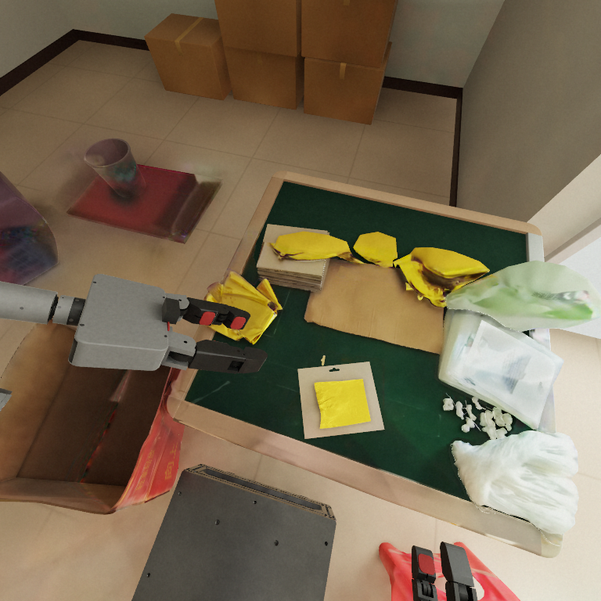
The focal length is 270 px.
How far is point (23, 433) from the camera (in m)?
0.85
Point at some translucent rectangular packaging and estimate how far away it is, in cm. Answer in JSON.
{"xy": [509, 383], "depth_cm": 65.2}
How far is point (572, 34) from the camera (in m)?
1.05
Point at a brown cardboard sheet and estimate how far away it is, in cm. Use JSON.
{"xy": [376, 298], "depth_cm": 79.5}
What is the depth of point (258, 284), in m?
0.82
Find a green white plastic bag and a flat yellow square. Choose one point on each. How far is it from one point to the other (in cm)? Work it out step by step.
Green white plastic bag: at (527, 285), depth ≈ 68.8 cm
Flat yellow square: at (352, 408), depth ≈ 66.1 cm
Gap in the image plane ≈ 55.0 cm
Depth gap = 68.8 − 66.1 = 2.7 cm
Straight-line distance = √(gap in the image plane² + depth gap²) = √(55.0² + 2.7²) = 55.1 cm
